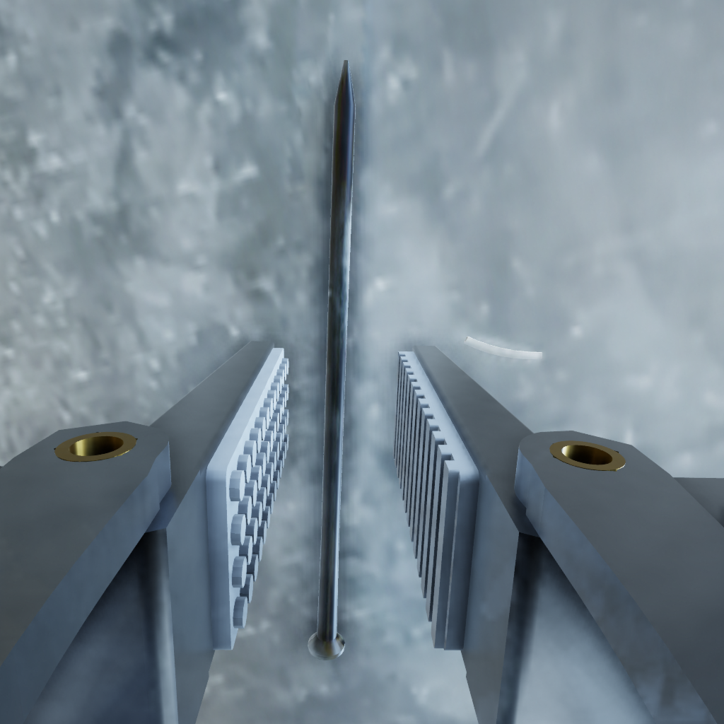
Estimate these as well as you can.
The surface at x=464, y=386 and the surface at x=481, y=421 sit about 1.4 cm from each other.
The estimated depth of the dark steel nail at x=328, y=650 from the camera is 12.9 cm.
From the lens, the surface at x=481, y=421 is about 6.6 cm away.
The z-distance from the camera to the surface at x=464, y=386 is 8.0 cm.
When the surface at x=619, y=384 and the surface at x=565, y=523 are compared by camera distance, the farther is the surface at x=619, y=384.
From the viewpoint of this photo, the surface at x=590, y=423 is 12.6 cm away.
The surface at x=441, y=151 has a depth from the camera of 11.0 cm.
